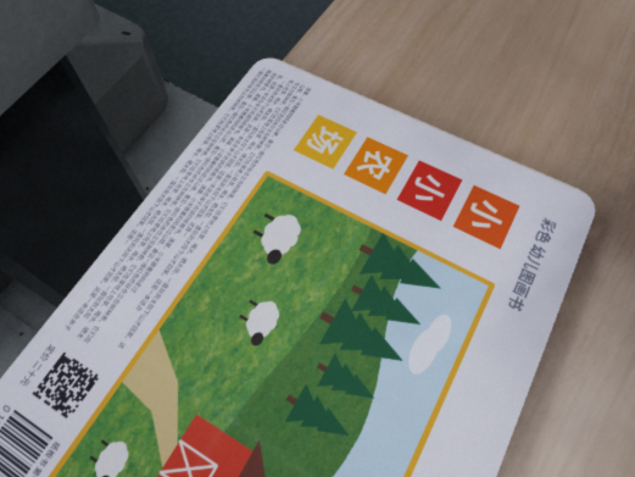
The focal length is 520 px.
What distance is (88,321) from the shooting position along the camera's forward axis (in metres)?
0.15

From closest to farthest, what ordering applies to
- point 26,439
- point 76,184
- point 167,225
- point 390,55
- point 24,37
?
point 26,439 < point 167,225 < point 390,55 < point 24,37 < point 76,184

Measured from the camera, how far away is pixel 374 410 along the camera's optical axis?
14.1 cm

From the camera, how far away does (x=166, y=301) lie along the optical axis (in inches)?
5.97

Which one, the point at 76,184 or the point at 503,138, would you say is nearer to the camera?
the point at 503,138

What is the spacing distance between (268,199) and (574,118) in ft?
0.39

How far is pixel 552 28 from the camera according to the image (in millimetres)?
216

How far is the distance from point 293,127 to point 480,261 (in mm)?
75

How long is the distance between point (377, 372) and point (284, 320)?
1.15 inches

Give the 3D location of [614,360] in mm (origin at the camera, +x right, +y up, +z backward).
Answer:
(88, -36, -162)

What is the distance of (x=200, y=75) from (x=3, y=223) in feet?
2.51

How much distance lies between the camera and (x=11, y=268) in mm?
356

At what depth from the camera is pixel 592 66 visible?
20.8 centimetres

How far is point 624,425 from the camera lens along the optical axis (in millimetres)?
154

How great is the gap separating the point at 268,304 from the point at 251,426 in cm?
3.3

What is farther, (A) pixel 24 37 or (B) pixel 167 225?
(A) pixel 24 37

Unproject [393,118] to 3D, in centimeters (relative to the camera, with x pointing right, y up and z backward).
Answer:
(2.6, 4.1, -18.0)

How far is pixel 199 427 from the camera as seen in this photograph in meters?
0.14

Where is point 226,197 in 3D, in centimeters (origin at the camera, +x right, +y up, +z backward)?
(-2.9, 1.3, -16.6)

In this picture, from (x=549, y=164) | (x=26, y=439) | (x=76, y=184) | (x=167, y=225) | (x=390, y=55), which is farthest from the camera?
(x=76, y=184)

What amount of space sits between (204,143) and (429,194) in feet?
0.25

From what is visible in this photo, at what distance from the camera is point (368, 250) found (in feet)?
0.52

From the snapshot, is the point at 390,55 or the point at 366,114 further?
the point at 390,55
